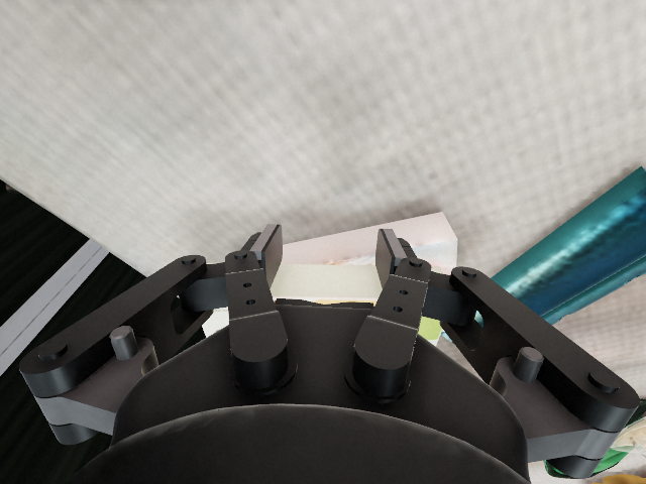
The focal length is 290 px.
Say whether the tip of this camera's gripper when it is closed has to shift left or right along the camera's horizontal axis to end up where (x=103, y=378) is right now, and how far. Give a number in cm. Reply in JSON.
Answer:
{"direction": "left", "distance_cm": 5.6}

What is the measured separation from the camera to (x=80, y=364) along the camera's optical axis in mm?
67

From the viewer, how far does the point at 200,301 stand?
0.11m

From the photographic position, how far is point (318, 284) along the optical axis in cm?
16.9

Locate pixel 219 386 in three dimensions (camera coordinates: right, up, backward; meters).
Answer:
(-0.022, -0.031, -0.061)

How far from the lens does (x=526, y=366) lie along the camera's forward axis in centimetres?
7.1

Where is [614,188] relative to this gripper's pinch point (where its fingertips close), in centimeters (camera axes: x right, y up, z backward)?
(17.6, 3.5, -2.1)

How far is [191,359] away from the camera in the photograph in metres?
0.07

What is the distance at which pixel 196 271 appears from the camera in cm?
10.5

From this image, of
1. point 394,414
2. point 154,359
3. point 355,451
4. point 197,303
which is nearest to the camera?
point 355,451

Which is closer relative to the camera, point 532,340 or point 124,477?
point 124,477

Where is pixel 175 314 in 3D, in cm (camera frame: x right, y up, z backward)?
(-5.7, -2.8, -11.1)

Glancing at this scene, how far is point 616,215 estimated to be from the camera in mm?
173

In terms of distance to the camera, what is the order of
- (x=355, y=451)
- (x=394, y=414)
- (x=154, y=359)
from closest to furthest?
1. (x=355, y=451)
2. (x=394, y=414)
3. (x=154, y=359)

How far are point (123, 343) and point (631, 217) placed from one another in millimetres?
255

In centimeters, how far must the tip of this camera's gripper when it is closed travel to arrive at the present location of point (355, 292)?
3.3

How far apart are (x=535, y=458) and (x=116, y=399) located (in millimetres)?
94

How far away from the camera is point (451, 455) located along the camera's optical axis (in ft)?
0.09

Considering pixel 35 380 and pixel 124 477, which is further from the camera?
pixel 35 380

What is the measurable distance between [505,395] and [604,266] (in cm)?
18.5

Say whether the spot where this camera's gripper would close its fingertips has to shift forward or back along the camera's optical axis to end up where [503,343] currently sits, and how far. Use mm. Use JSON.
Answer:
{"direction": "back", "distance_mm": 73}

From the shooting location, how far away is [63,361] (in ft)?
0.21

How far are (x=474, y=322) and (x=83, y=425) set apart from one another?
4.87 inches

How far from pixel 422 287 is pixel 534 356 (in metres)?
0.03

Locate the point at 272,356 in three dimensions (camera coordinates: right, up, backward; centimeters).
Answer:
(-1.0, -2.3, -5.8)

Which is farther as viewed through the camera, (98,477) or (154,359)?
(154,359)

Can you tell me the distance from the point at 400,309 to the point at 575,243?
0.592 ft
